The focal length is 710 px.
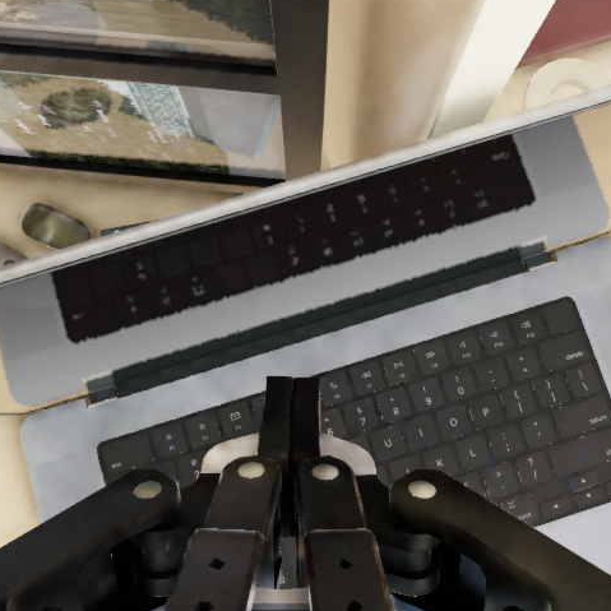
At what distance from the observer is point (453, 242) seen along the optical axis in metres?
0.291

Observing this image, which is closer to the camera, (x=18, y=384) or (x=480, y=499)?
(x=480, y=499)

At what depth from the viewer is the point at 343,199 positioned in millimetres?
182

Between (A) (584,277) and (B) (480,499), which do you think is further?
(A) (584,277)

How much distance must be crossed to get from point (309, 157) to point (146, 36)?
0.361 feet

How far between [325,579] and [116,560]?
53 mm

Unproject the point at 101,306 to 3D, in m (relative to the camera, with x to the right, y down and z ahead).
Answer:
(-0.061, 0.000, 0.214)

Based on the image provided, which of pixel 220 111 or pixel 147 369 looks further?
pixel 147 369

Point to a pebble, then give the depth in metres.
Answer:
(42, 227), 0.401 metres

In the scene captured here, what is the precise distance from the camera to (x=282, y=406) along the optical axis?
168 millimetres

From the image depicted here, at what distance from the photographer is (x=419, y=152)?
0.167 m

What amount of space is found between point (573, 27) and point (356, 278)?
8.87 inches

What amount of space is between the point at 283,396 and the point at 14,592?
0.247 feet

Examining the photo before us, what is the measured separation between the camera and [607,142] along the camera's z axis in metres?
0.207

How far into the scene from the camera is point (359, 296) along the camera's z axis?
0.358 m

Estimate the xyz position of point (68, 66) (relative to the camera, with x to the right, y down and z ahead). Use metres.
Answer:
(-0.092, -0.093, 0.278)

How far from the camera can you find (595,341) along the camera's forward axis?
401 mm

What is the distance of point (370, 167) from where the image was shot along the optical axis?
6.57 inches
